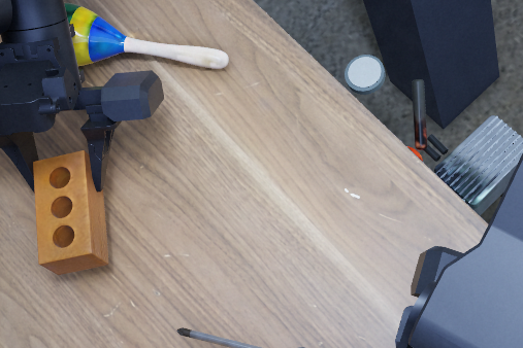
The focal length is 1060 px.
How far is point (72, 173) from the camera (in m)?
0.936
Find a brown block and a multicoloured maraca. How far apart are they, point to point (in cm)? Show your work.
Brown block: pixel (58, 205), depth ≈ 94.2 cm
Multicoloured maraca: pixel (89, 28), depth ≈ 99.3 cm
Offset across the image ≈ 17.0 cm
Depth offset = 99.3 - 94.2 = 5.1 cm
Distance = √(offset across the image² + depth offset²) = √(17.0² + 5.1²) = 17.7 cm
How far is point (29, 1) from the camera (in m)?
0.857
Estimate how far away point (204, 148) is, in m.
0.986
